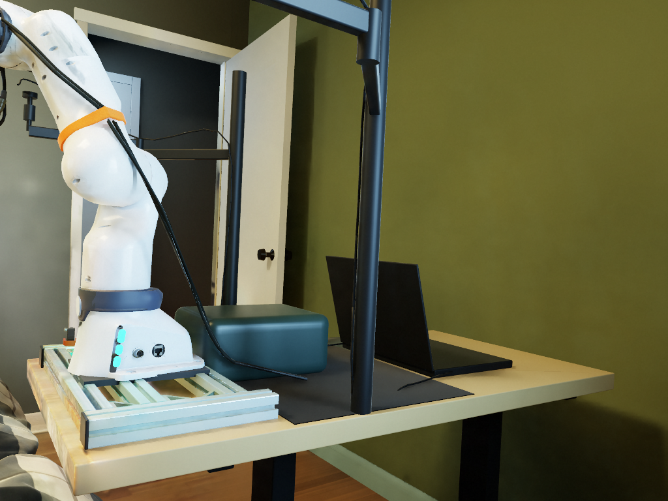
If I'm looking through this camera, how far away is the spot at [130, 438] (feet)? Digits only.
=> 2.4
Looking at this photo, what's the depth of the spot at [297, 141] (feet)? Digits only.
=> 9.1
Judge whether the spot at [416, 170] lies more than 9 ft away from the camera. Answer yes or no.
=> No.
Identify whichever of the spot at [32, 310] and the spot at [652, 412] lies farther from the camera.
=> spot at [32, 310]
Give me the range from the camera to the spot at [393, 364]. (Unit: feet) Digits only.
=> 4.1
